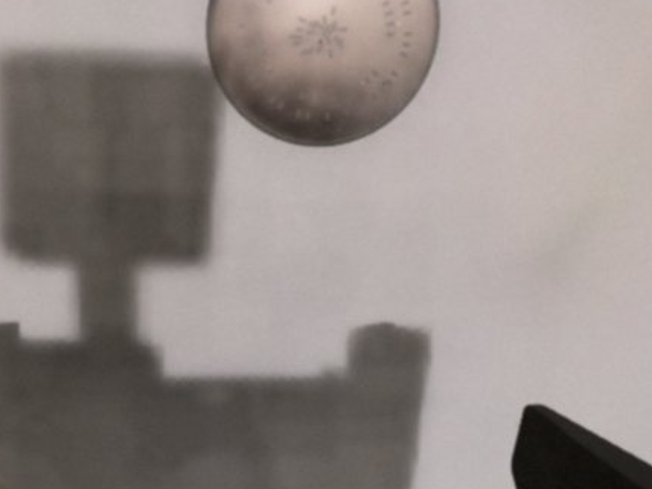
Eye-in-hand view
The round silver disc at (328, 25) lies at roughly 14.8 cm from the camera.
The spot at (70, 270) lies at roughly 16.4 cm from the camera.
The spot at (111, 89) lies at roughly 14.8 cm from the camera.
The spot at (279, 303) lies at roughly 17.7 cm from the camera.
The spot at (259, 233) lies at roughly 16.8 cm from the camera.
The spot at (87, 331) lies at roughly 17.1 cm from the camera.
